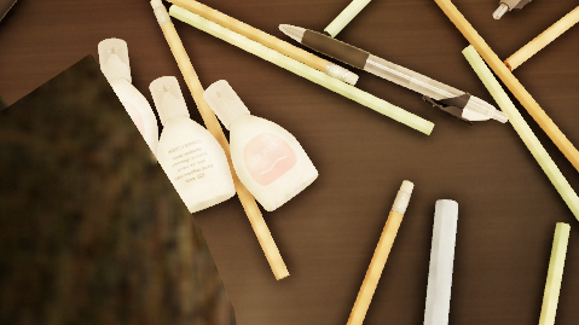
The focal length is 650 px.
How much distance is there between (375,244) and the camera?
14.18 inches

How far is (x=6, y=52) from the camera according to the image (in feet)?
1.298

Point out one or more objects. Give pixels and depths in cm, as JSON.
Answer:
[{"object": "green pencil", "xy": [475, 59], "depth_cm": 38.0}, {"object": "pen", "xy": [458, 100], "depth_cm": 37.0}, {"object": "tan pencil", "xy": [264, 238], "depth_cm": 35.5}, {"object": "pink label bottle", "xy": [271, 183], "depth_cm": 35.0}]

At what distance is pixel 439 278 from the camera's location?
0.343 m

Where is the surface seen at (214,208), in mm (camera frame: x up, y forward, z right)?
(-26, 367, -43)

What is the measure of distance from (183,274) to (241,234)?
324 mm

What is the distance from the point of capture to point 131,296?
0.030 meters

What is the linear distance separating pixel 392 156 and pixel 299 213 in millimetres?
63

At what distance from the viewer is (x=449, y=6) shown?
390mm

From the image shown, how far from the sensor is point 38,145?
0.020 meters

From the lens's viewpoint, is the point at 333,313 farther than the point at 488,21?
No

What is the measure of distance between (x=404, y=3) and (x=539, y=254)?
0.170 metres

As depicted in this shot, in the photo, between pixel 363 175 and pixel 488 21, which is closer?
pixel 363 175

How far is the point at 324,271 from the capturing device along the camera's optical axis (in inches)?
14.05

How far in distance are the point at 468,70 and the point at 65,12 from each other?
24.9cm

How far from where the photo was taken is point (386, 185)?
36.9cm

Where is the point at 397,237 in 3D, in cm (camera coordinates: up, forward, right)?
(-4.2, 36.1, 6.0)

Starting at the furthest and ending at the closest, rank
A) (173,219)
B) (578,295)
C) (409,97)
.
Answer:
(409,97) > (578,295) > (173,219)
